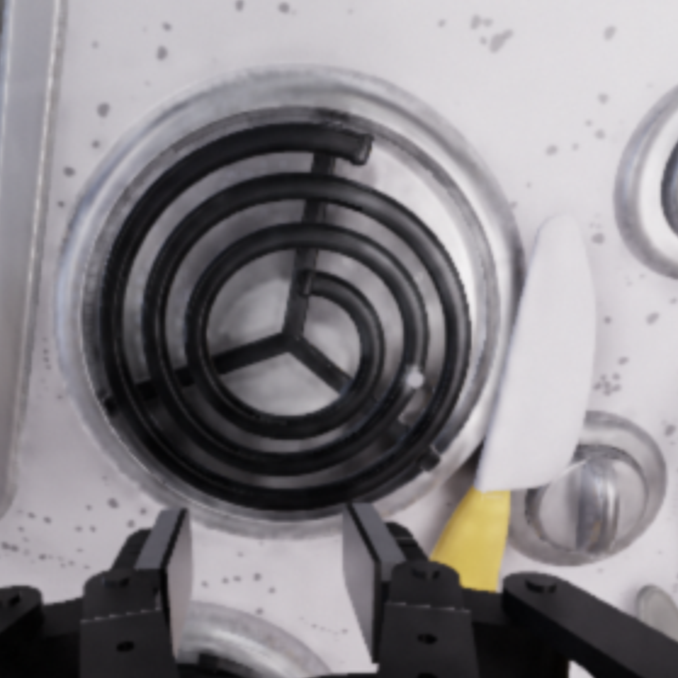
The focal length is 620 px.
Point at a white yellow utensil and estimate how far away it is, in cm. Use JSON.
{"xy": [533, 399], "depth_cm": 17.0}
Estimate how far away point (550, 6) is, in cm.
15.1
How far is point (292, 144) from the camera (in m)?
0.146
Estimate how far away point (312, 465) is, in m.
0.175
